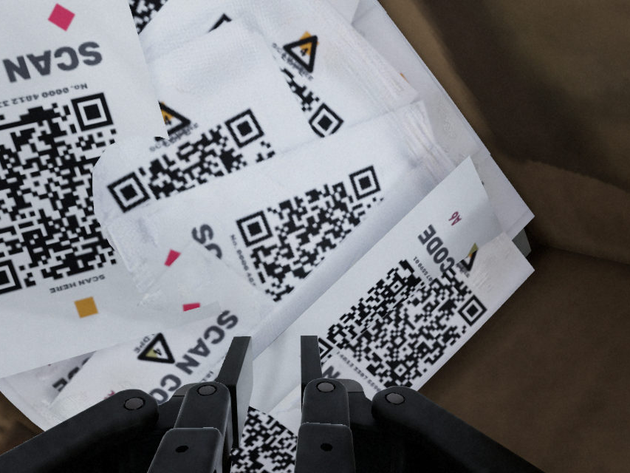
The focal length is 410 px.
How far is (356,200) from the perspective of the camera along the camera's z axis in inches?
7.36

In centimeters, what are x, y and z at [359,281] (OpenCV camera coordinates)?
(2.0, 2.0, 18.4)

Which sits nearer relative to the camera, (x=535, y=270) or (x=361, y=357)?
(x=361, y=357)

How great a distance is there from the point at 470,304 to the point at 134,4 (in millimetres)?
205

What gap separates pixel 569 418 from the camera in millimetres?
167

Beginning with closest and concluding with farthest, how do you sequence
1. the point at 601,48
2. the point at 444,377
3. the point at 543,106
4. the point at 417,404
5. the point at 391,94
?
the point at 417,404 → the point at 601,48 → the point at 543,106 → the point at 391,94 → the point at 444,377

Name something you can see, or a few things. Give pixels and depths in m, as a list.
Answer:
- white qr code card (431, 233): 0.190 m

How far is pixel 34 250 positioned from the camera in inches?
6.41

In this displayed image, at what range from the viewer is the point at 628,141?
0.480ft

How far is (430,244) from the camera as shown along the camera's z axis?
0.19 m

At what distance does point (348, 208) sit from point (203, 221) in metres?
0.06

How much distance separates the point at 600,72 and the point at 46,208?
204 mm

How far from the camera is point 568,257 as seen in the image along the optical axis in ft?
0.74

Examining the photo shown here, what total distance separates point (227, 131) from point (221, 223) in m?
0.04

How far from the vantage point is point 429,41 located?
0.18m

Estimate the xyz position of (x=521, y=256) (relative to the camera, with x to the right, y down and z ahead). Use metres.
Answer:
(0.109, 0.011, 0.218)

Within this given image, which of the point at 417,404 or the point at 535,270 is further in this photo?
the point at 535,270

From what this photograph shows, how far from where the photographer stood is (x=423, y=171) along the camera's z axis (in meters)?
0.20
